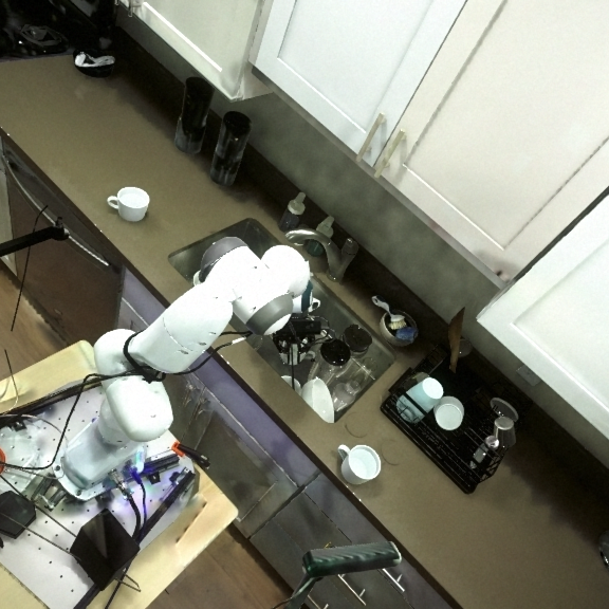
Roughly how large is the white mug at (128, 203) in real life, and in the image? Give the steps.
True size: about 10.4 cm
Edge pixels: (119, 213), (143, 190)
Size in pixels = sqrt((143 - 119)^2 + (213 - 190)^2) = 33 px
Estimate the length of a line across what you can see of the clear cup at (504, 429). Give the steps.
True size: about 8.1 cm
Edge pixels: (504, 416), (504, 447)
Size in pixels = 447 - 416 = 31 px
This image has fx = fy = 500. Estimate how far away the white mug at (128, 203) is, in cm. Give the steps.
Distance from the camera = focal length * true size / size in pixels = 500 * 10.4 / 33 = 157.6 cm
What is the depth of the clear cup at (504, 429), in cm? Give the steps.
Distance from the camera = focal length * true size / size in pixels = 500 * 8.1 / 31 = 130.6 cm
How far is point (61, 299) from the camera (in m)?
1.965
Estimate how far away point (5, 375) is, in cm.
202.0
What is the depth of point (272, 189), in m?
1.871
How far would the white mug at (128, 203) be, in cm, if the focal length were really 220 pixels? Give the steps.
Distance from the camera = focal length * true size / size in pixels = 220 * 10.4 / 33 = 69.3 cm
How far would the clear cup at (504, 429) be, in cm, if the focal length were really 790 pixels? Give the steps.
Distance from the camera = focal length * true size / size in pixels = 790 * 8.1 / 31 = 206.4 cm
